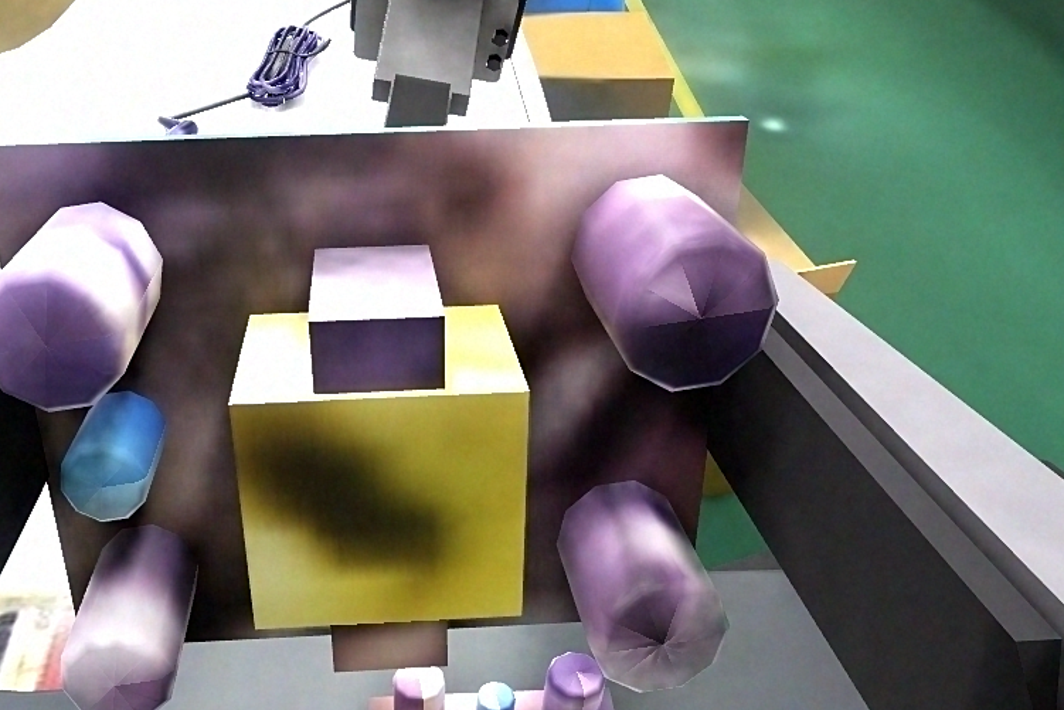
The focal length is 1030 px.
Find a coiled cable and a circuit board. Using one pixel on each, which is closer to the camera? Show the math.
Coiled cable: pixel (272, 70), depth ≈ 51.3 cm
Circuit board: pixel (381, 381), depth ≈ 6.2 cm
Comparison: 6.2 < 51.3
Closer: circuit board
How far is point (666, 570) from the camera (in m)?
0.071
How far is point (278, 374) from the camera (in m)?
0.065
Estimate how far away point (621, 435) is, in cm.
8.1
